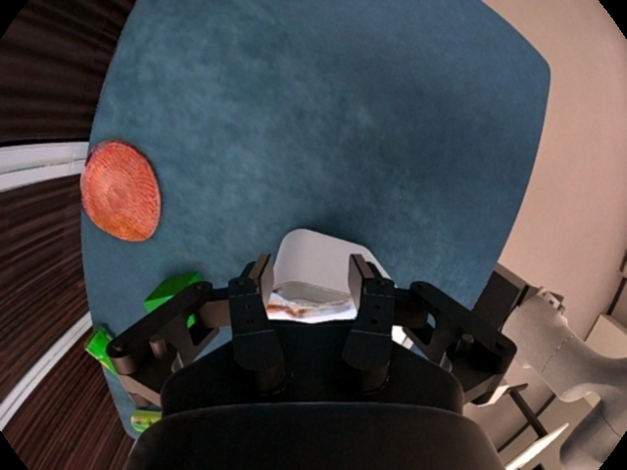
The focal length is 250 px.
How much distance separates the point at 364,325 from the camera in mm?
72

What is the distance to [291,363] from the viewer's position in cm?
6.4

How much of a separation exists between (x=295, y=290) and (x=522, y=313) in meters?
0.51

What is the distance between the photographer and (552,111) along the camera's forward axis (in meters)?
0.92

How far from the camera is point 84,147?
323 mm

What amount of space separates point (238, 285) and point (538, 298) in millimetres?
594

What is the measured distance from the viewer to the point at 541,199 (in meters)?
1.09

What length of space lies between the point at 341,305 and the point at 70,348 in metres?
0.92

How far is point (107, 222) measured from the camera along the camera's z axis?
1.038ft

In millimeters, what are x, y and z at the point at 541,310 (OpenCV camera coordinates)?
(467, 156, 357)

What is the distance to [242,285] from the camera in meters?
0.11

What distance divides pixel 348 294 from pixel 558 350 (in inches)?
18.04

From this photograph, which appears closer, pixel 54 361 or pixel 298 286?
pixel 298 286

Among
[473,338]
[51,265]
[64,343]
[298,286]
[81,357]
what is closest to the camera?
[473,338]

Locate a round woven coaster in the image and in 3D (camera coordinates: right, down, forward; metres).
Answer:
(112, 175), at (-0.306, -0.090, 0.295)

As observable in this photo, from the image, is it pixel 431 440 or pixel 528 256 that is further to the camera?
pixel 528 256

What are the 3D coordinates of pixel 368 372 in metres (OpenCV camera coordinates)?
(0.013, 0.031, 0.051)

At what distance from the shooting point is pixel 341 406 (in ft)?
0.08
